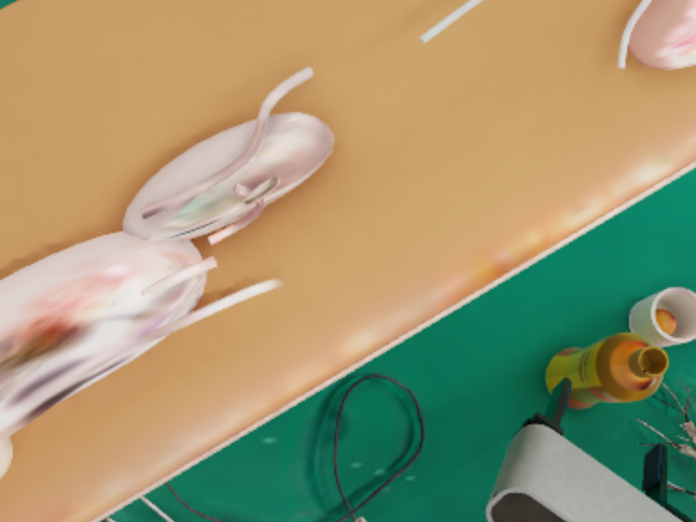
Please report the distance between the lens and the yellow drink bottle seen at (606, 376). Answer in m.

0.787

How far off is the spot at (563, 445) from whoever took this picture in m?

0.627

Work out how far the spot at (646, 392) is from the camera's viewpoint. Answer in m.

0.787

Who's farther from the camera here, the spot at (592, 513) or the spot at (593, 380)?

spot at (593, 380)

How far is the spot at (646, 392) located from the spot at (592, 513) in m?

0.244

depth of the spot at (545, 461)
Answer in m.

0.598

